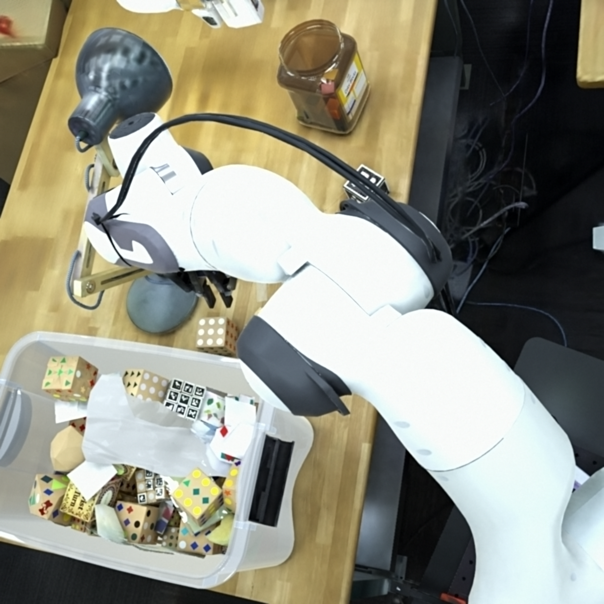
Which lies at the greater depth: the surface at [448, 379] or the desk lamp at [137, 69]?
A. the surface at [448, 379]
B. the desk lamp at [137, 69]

B

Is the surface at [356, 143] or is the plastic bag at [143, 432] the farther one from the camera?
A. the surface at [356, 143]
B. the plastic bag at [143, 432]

A

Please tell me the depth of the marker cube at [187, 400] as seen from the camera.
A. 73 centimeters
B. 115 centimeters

B

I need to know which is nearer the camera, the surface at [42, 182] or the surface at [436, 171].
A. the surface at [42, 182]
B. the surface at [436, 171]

A

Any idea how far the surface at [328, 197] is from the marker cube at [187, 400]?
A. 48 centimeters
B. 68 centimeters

A

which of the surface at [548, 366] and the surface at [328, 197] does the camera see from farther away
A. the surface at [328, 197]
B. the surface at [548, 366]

A

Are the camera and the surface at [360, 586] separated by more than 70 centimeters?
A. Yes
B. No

A

